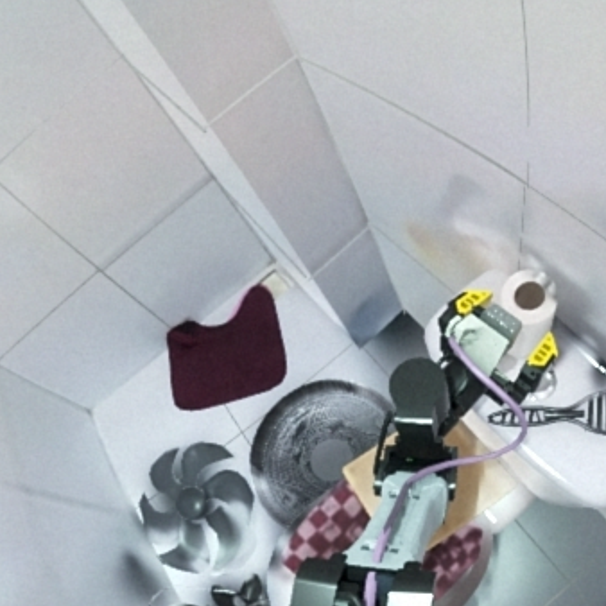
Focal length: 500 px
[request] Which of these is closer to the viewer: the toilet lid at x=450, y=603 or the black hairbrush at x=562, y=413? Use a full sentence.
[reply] The toilet lid at x=450, y=603 and the black hairbrush at x=562, y=413 differ in depth, and the closer of them is the black hairbrush.
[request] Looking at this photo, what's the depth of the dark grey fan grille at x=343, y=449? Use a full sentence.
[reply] The camera depth at the dark grey fan grille at x=343, y=449 is 137.8 cm.
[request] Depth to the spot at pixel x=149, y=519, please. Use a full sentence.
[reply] The photo places the spot at pixel x=149, y=519 at a depth of 141.3 cm.
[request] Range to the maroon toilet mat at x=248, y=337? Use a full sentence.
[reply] The photo places the maroon toilet mat at x=248, y=337 at a depth of 164.9 cm.
